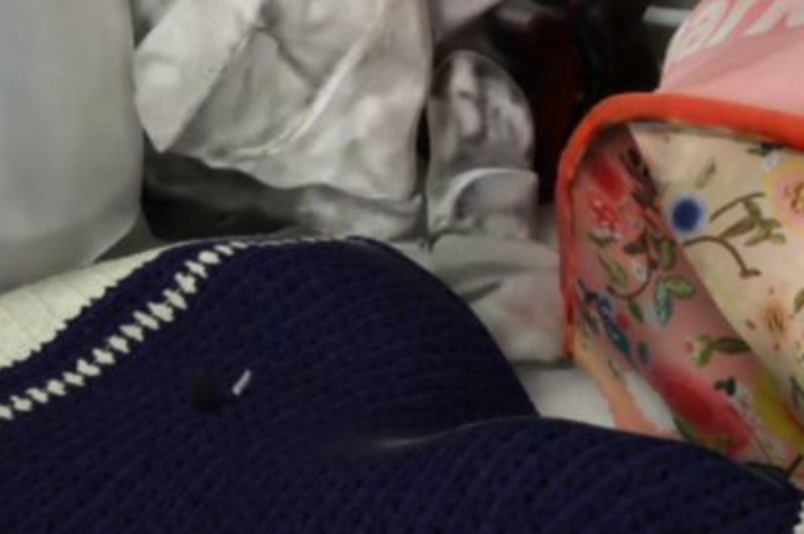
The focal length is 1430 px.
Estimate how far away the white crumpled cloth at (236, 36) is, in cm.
64.7
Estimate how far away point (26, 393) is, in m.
0.619
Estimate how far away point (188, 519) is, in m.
0.542
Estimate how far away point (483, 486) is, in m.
0.482
